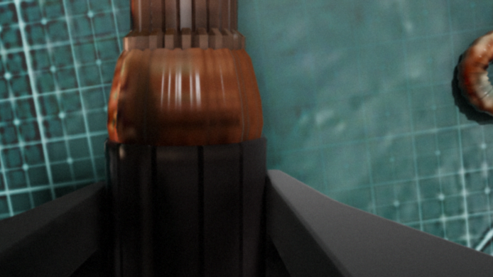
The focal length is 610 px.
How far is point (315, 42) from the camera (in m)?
0.127
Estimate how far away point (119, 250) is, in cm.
10.4
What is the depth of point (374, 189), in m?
0.132
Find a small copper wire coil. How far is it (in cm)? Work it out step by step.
Position in the image: (483, 99)
Edges: (479, 37), (479, 111)
Apparent size = 111 - 37 = 74 px
Real size ≈ 1.5 cm
Depth = focal length × real size / apparent size = 610 × 1.5 / 74 = 12.4 cm
